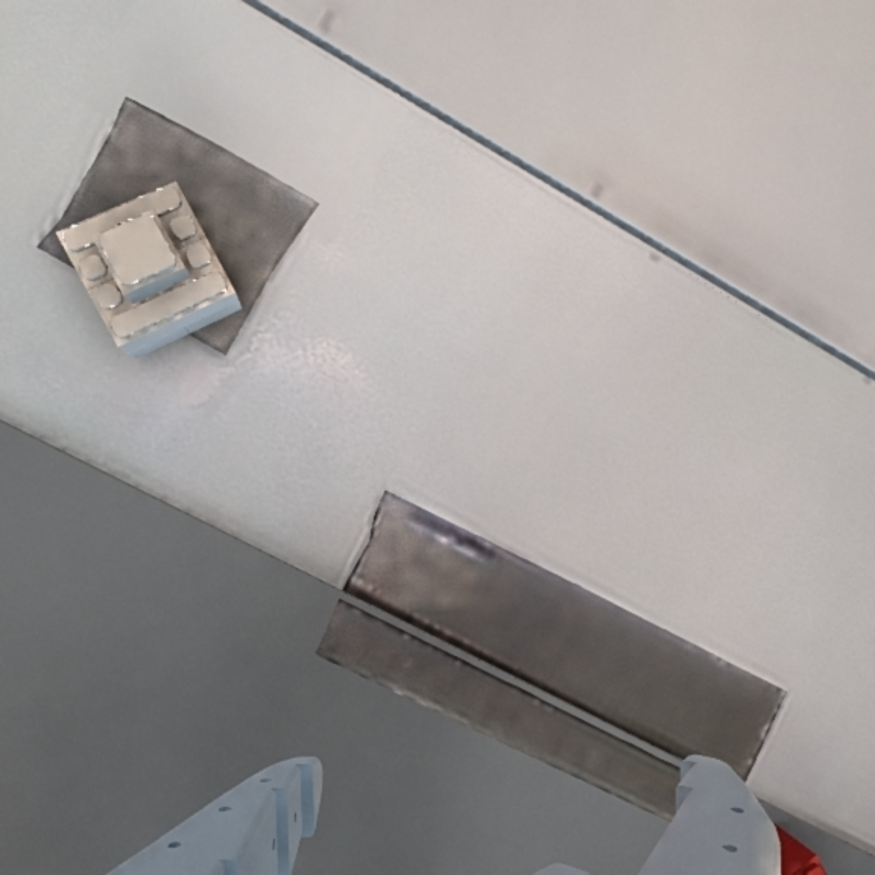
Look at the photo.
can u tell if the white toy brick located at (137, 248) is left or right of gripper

left

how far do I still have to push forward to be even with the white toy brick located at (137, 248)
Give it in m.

around 0.048 m

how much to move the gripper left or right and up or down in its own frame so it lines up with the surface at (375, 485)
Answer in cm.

left 1.3 cm, up 4.3 cm

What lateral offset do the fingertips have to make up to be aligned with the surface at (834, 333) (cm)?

right 13.5 cm

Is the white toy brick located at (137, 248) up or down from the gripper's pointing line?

up

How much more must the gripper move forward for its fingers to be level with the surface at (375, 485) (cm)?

around 8.6 cm

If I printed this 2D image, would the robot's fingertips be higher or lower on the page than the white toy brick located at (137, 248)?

lower

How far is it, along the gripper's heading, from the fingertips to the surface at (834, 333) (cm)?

around 11.6 cm

